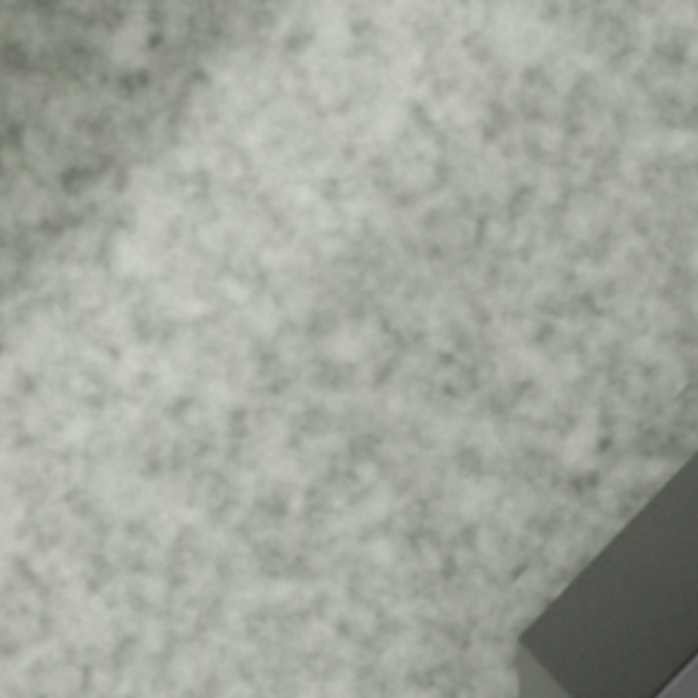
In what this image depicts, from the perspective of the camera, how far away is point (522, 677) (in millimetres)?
789

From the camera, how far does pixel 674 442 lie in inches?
33.00

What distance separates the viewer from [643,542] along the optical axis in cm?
75.8

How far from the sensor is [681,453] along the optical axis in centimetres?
83.8

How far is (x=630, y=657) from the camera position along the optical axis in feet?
2.13

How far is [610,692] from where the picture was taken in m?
0.64

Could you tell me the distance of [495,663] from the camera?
0.83m
